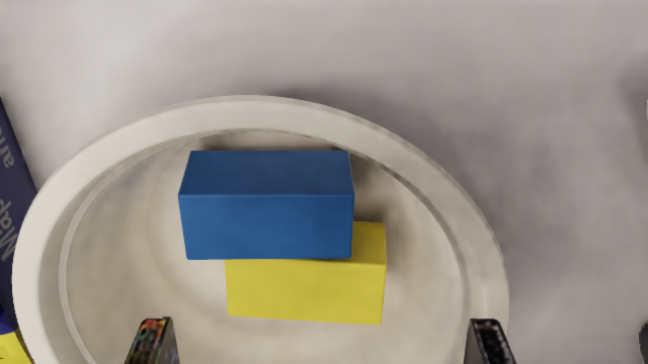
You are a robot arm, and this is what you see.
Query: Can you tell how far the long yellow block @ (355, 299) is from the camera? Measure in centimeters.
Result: roughly 21.5 cm
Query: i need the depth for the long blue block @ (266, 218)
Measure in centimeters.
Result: roughly 19.8 cm
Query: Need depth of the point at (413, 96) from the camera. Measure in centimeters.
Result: roughly 21.3 cm
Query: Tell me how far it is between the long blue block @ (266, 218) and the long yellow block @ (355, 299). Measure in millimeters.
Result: roughly 47 mm
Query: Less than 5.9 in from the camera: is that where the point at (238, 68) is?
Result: no
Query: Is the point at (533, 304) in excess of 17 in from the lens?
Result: no
